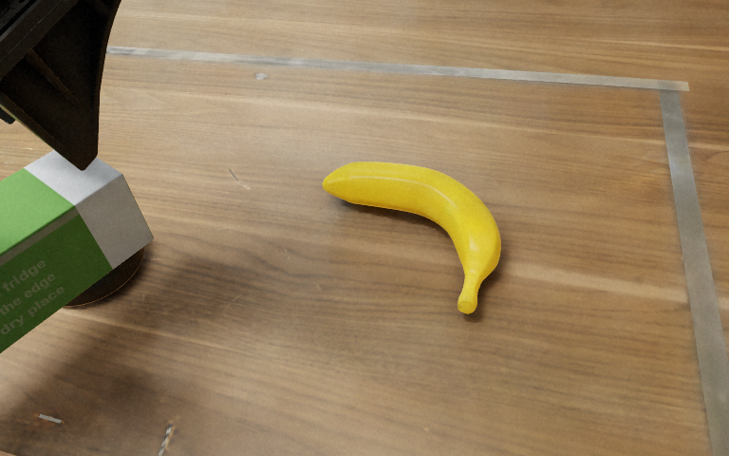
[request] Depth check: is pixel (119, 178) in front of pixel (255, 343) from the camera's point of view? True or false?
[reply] True
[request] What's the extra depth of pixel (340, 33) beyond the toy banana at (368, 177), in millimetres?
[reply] 238
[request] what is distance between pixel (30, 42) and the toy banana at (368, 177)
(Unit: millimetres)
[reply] 259
